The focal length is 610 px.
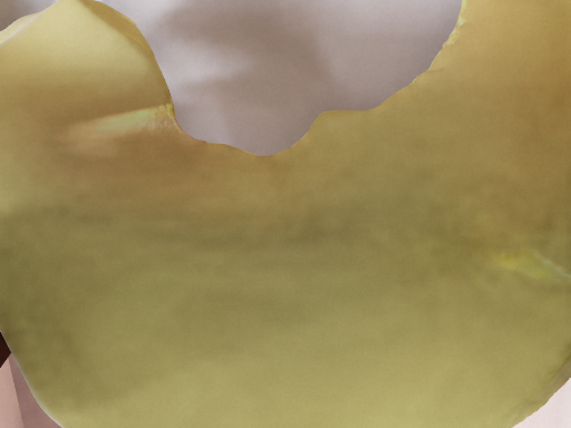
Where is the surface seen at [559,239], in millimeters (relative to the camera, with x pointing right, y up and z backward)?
(23, -2, -51)

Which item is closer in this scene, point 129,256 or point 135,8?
point 129,256

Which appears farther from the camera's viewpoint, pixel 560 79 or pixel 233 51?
pixel 233 51

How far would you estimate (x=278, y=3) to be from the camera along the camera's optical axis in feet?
0.319

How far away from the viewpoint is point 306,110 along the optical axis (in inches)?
4.08

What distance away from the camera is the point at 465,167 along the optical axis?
54mm

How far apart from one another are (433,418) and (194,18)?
0.071 meters

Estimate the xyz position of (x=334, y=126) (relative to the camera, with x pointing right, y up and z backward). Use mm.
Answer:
(5, 8, -58)

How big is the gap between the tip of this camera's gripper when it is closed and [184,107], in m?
0.038

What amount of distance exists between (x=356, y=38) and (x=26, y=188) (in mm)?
65

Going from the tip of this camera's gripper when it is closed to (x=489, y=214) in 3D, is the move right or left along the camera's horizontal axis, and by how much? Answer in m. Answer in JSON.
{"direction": "right", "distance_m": 0.016}

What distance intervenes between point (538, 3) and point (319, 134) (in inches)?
1.07

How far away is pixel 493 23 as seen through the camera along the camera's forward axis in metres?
0.061

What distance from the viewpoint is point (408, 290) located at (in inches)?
2.22

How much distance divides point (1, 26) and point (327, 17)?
0.053m

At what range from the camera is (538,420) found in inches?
5.06

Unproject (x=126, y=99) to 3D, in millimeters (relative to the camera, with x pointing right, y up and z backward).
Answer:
(-15, 11, -58)

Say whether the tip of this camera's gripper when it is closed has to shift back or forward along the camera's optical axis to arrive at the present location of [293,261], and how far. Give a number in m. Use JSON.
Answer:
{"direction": "back", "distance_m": 0.024}

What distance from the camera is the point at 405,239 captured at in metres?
0.055

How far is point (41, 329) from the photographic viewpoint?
54mm

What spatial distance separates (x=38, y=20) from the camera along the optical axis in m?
0.061

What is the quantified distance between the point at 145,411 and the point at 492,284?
3.5cm

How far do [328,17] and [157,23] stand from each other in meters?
0.028

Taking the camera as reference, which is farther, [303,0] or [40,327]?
[303,0]

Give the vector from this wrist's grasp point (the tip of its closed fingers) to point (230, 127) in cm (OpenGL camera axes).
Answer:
(-1.1, 1.8, -2.6)
